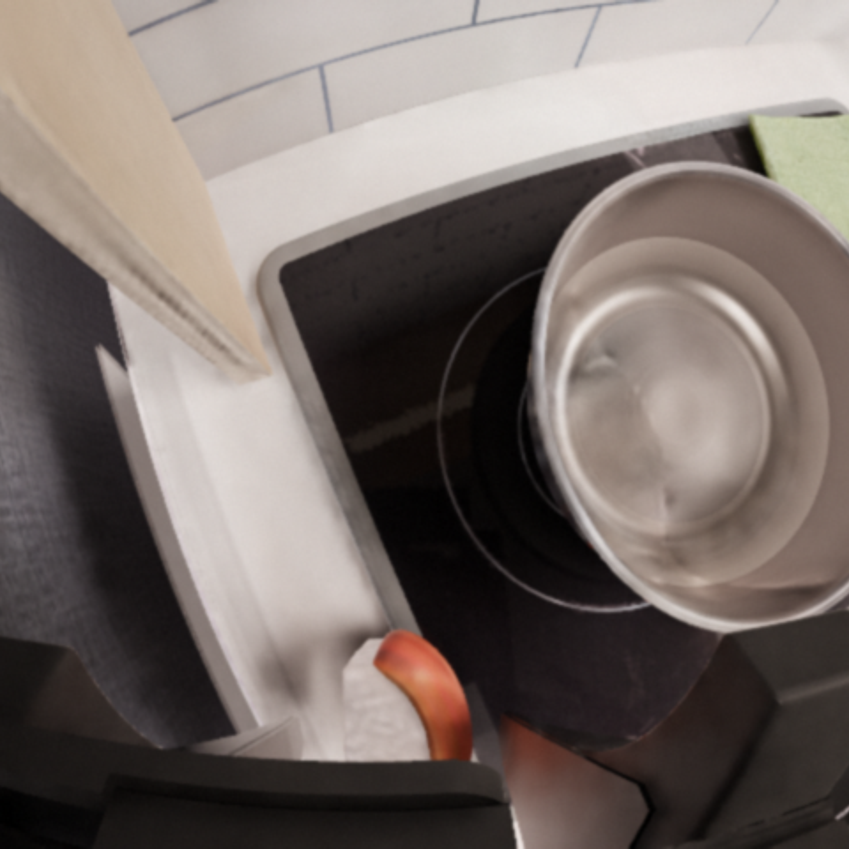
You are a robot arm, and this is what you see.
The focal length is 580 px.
(1) What two moves in the plane at right angles to the fingers would put the TCP in line with the silver metal pot near column 688, row 282?
(A) right by 9.6 centimetres; down by 11.1 centimetres
(B) left by 9.6 centimetres; down by 11.1 centimetres
(C) left by 9.6 centimetres; up by 11.1 centimetres
(D) right by 9.6 centimetres; up by 11.1 centimetres
Solution: D
(2) up or down in the picture so the gripper points at the point at column 789, row 416
(A) up
(B) down
Solution: A
(3) Calculate the end-effector-frame translation, excluding approach, that aligns the gripper with the point at column 181, row 496.
(A) left by 6.5 centimetres; up by 5.0 centimetres
(B) right by 6.5 centimetres; up by 5.0 centimetres
(C) right by 6.5 centimetres; down by 5.0 centimetres
(D) left by 6.5 centimetres; down by 5.0 centimetres
Solution: A
(4) From the wrist camera view, how far is the point at column 243, row 144 from the fingertips?
(A) 33.1 centimetres
(B) 18.3 centimetres
Solution: B
